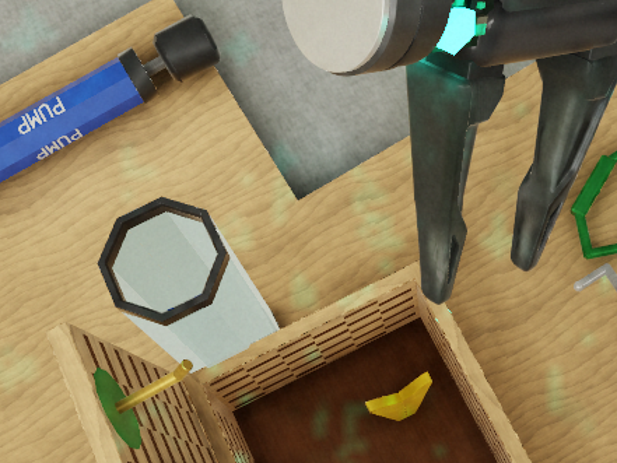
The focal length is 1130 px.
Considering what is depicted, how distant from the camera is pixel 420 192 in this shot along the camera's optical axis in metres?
0.341

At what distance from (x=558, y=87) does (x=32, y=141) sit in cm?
25.4

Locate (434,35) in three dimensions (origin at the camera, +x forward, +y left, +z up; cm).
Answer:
(28.3, -3.2, 4.9)

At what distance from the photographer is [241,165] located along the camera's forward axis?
514 millimetres

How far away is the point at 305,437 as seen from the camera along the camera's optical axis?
1.528ft

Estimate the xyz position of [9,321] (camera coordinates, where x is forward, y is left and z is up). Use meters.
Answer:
(0.505, 0.132, -0.039)

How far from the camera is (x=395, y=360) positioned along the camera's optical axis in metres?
0.471

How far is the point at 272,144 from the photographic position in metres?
0.533

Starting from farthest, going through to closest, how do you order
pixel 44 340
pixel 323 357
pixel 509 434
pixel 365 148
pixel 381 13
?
pixel 365 148 → pixel 44 340 → pixel 323 357 → pixel 509 434 → pixel 381 13

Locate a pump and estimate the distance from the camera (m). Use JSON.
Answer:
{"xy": [195, 56], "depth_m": 0.514}

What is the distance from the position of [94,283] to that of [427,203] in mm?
213

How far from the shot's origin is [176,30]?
514 mm

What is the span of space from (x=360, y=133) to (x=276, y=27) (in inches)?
2.87

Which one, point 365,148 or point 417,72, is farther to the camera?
point 365,148

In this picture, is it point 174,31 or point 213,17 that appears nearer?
point 174,31

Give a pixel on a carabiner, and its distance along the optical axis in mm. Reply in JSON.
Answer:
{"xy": [609, 162], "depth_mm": 485}

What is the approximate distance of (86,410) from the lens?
318 mm

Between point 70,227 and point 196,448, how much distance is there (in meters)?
0.160

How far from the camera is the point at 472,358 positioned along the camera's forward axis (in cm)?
40.9
